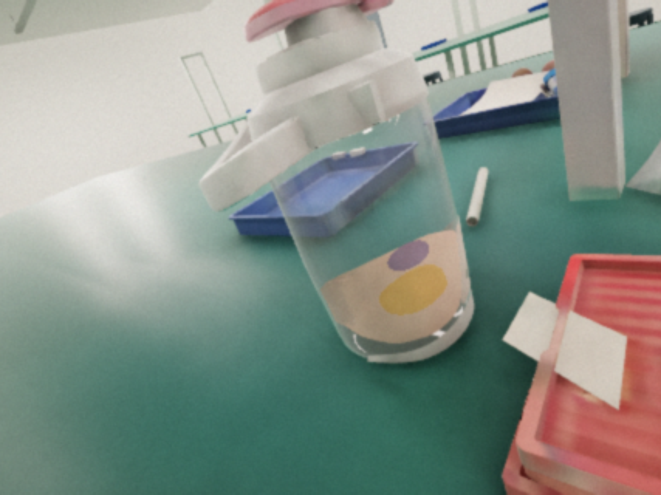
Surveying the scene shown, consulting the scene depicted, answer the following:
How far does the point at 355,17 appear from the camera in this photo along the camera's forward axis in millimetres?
138

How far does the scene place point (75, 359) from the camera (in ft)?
1.061

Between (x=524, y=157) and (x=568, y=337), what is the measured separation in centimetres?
28.5

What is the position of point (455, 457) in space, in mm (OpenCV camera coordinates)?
(46, 77, 138)

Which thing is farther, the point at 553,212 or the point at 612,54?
the point at 553,212

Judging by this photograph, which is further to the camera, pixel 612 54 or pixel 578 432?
pixel 612 54

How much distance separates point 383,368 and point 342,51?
0.144 m

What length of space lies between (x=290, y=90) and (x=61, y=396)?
281 millimetres

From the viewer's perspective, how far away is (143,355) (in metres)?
0.289

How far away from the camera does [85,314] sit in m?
0.410

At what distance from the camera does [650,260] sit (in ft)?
0.490

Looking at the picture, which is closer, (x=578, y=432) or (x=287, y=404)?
(x=578, y=432)

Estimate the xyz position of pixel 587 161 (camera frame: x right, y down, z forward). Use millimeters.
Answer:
(171, -57, 246)

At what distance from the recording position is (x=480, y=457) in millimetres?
135

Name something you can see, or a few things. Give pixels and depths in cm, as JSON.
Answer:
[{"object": "white stick", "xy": [474, 211], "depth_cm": 28.2}, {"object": "clear bottle", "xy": [359, 243], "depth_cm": 15.4}]

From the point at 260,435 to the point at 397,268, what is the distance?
0.104m

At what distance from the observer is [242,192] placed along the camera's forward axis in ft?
0.419

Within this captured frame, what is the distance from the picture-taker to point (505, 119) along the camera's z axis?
0.465 m
